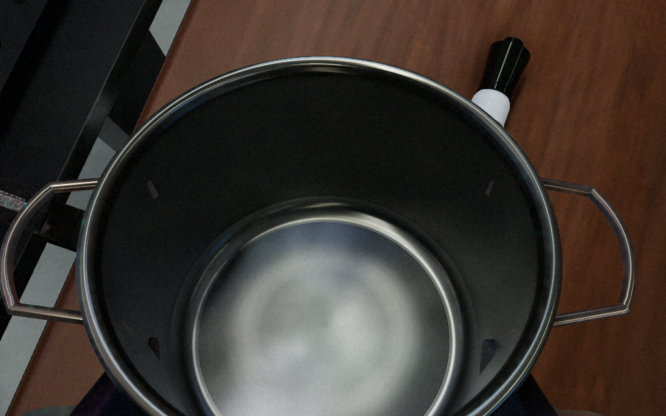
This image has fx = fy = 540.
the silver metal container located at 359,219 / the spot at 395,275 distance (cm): 2.4
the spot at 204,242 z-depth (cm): 17.1
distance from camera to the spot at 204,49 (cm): 25.1
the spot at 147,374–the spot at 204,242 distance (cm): 6.5
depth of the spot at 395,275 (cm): 17.6
